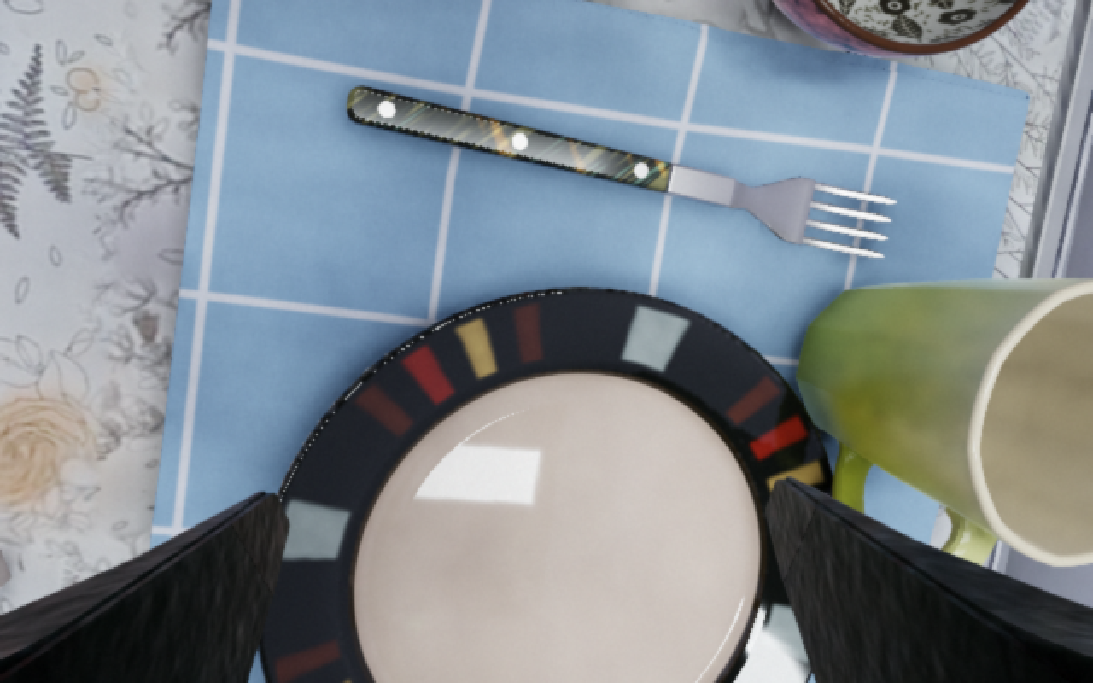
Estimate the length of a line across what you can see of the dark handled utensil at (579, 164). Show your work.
Physical span ≈ 17.7 cm
Opposite edges: (348, 117), (809, 212)
Apparent span = √((809 - 348)² + (212 - 117)²) = 471 px
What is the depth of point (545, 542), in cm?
29.3
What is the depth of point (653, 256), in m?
0.295
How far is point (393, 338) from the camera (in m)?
0.276
